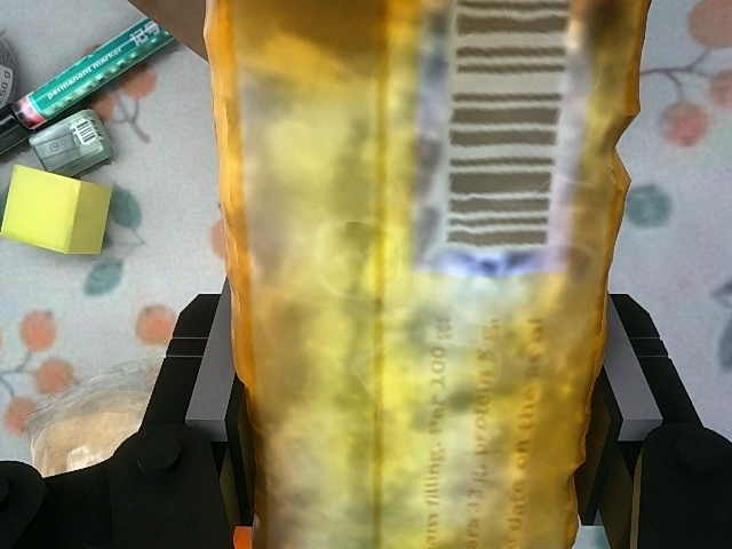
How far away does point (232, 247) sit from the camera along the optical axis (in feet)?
0.31

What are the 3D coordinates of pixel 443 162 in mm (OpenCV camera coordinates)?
(9, -13, 87)

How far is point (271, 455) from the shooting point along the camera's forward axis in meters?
0.11

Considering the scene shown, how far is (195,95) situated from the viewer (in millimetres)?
386

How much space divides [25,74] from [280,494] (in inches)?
14.11

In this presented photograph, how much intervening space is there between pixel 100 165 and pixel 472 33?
1.134ft

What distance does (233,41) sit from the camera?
3.25 inches

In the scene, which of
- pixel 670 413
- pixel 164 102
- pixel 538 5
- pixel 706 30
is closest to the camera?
pixel 538 5

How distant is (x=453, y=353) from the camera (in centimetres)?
9.8

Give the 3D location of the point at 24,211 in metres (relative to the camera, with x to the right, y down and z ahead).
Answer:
(-0.161, -0.030, 0.360)

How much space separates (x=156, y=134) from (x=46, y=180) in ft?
0.19

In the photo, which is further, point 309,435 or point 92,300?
point 92,300

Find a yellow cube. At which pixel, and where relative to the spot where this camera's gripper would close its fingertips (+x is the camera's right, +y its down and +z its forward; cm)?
[47,214], offset (-15.7, -3.6, 23.0)

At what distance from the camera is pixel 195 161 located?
38.7 cm

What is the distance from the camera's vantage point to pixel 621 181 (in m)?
0.09

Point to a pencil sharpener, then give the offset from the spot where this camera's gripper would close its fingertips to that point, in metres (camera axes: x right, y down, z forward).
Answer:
(60, 148), offset (-0.160, -0.071, 0.251)

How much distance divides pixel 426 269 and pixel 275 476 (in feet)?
0.12

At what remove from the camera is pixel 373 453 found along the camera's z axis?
10.5cm

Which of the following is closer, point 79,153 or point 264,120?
point 264,120
